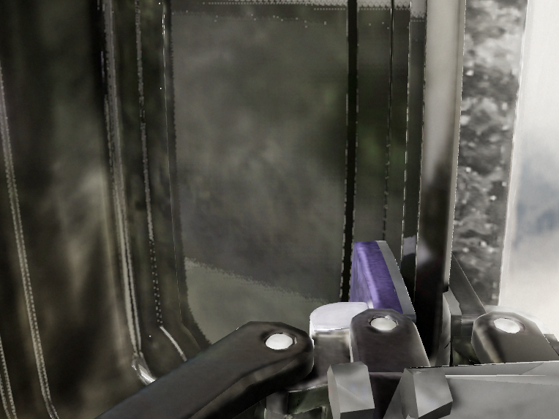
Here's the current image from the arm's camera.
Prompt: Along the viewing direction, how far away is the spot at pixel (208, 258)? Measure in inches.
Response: 9.4 in

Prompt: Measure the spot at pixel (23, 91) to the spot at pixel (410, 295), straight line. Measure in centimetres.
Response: 13.5 cm

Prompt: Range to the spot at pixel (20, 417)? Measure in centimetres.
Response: 24.7 cm

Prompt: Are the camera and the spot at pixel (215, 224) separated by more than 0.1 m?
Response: yep

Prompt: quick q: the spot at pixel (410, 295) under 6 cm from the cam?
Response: nope

